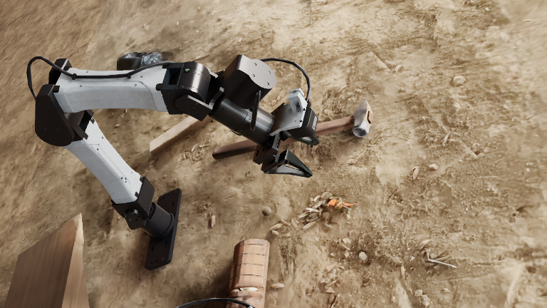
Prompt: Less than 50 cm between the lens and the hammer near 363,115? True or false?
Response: false

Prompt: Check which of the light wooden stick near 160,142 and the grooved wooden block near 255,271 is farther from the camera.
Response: the light wooden stick

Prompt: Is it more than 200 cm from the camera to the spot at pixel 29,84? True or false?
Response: false

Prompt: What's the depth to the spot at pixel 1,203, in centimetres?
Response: 180.8 cm

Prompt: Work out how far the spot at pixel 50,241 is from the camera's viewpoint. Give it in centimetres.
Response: 129.0 cm

